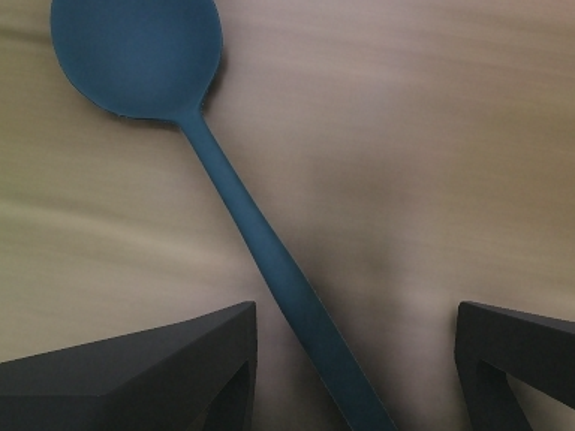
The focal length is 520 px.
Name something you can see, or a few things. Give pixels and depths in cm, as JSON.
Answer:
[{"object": "dark teal spoon", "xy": [159, 51], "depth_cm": 13.8}]

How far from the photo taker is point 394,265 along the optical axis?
0.122 metres

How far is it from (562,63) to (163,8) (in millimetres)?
107

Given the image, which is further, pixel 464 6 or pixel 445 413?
pixel 464 6

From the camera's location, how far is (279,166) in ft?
0.427

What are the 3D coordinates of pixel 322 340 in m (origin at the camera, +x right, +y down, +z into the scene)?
(0.007, 0.026, 0.108)

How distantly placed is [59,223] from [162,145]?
0.102ft

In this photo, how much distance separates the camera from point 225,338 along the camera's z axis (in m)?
0.078

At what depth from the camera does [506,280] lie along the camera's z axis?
119 millimetres

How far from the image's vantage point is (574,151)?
0.129 metres

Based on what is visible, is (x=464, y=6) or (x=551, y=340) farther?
(x=464, y=6)

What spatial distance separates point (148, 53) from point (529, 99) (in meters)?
0.101

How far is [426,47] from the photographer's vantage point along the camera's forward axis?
0.139 m

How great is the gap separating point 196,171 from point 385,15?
0.223ft

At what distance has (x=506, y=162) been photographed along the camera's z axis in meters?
0.128

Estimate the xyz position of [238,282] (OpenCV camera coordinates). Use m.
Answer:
(-0.011, 0.016, 0.122)

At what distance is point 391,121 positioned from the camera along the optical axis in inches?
5.24
